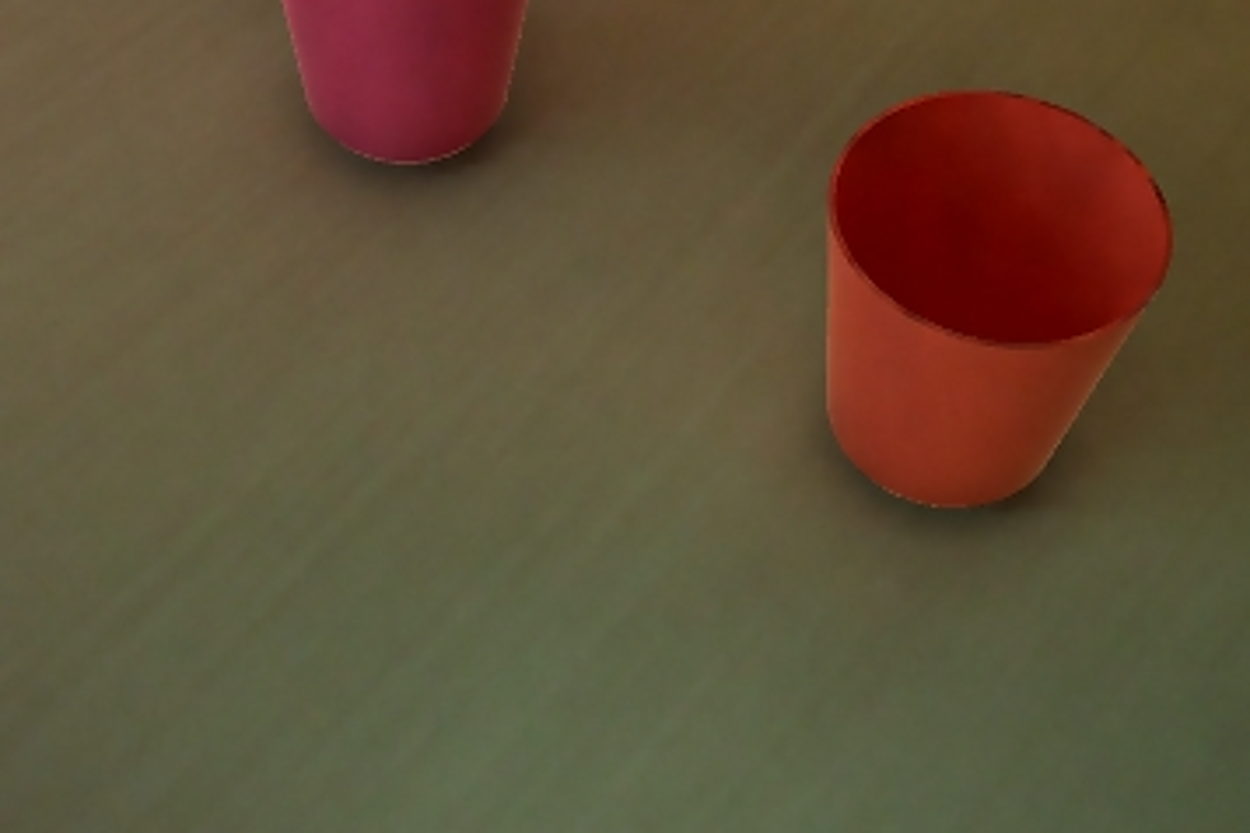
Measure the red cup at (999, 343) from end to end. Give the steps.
Physical size: about 9.9 cm
Edges: (999, 91), (999, 500)
Size in pixels = 500 - 91 = 409 px
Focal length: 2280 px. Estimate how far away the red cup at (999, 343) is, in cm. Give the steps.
Distance = focal length * physical size / size in pixels = 2280 * 9.9 / 409 = 55.2 cm
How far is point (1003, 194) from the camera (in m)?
0.559
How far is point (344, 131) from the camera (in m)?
0.624
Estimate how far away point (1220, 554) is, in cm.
55.5
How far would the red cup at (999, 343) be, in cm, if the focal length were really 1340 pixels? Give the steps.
Distance = focal length * physical size / size in pixels = 1340 * 9.9 / 409 = 32.4 cm
